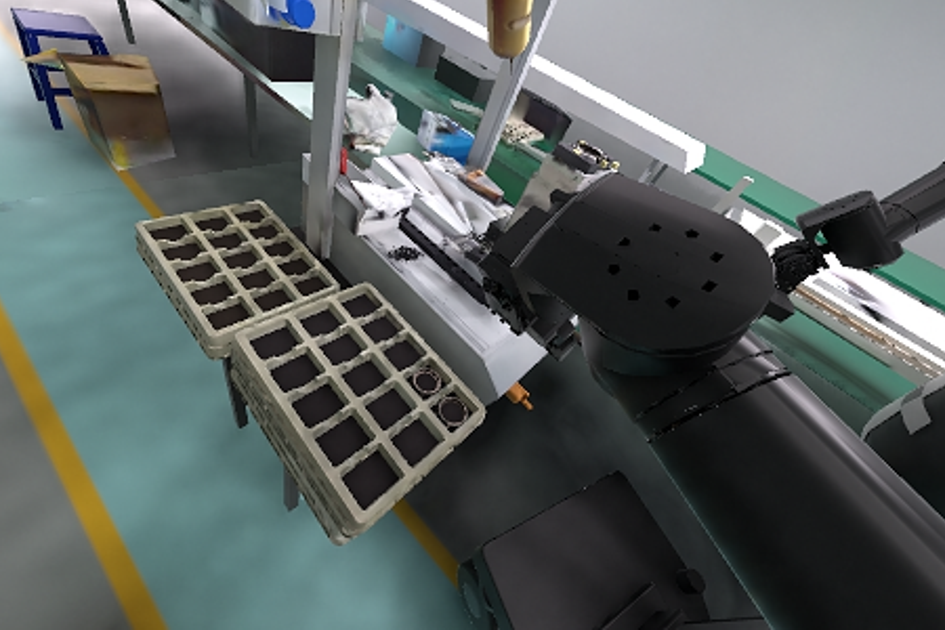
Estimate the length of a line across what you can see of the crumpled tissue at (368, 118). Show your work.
True span: about 14.1 cm
Opposite edges: (353, 133), (388, 102)
Span in pixels = sqrt((388 - 353)^2 + (133 - 102)^2) = 47 px
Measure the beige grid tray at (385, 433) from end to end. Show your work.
True span: about 30.3 cm
Opposite edges: (267, 319), (415, 482)
Span in pixels = sqrt((415 - 267)^2 + (482 - 319)^2) = 220 px
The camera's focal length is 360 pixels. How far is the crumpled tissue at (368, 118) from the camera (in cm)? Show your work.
Depth = focal length * true span / span in pixels = 360 * 14.1 / 47 = 108.0 cm
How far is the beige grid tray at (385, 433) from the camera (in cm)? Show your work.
Depth = focal length * true span / span in pixels = 360 * 30.3 / 220 = 49.6 cm
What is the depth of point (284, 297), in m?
0.63
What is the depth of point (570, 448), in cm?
151.8
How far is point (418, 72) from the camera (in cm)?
204.8
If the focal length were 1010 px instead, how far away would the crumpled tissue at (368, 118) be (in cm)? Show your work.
Depth = focal length * true span / span in pixels = 1010 * 14.1 / 47 = 303.0 cm
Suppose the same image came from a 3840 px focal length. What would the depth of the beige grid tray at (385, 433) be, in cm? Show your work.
Depth = focal length * true span / span in pixels = 3840 * 30.3 / 220 = 528.9 cm
